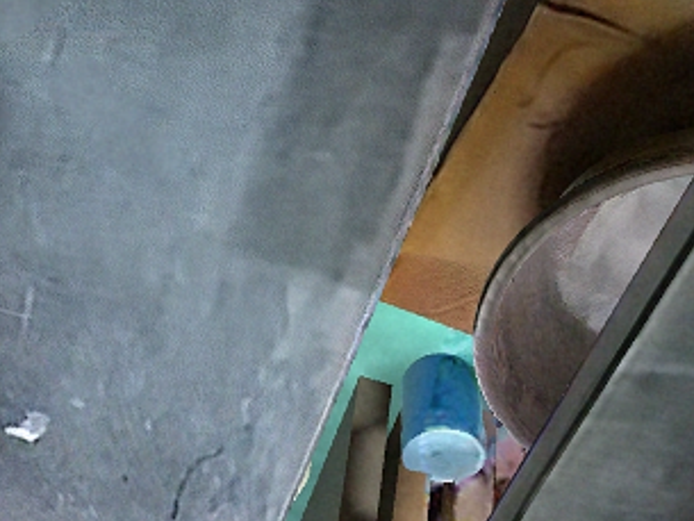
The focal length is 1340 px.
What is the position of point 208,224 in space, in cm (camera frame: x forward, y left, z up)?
(28.3, 2.9, 0.8)

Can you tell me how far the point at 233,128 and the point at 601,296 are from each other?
1.817 ft

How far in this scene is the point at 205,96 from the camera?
26.3cm

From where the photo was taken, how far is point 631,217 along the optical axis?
2.474 feet

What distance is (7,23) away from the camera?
0.840ft

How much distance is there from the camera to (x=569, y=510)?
1.088 ft

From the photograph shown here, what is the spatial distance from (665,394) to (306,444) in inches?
3.31

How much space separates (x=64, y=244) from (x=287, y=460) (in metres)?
0.080

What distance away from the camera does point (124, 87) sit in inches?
10.35

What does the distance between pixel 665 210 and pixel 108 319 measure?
503mm

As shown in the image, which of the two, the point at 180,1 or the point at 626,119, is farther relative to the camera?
the point at 626,119

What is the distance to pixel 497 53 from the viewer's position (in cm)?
72.6

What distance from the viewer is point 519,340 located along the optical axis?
2.505ft

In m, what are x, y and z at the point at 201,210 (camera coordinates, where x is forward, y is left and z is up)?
(0.280, 0.031, 0.011)

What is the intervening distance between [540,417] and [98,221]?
1.721 feet

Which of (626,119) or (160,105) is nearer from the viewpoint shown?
(160,105)

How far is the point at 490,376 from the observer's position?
0.733 m

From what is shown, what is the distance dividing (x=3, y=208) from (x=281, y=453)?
9.2 centimetres

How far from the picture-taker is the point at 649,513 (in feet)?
1.080

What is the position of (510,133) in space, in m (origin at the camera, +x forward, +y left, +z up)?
(0.730, -0.087, 0.068)
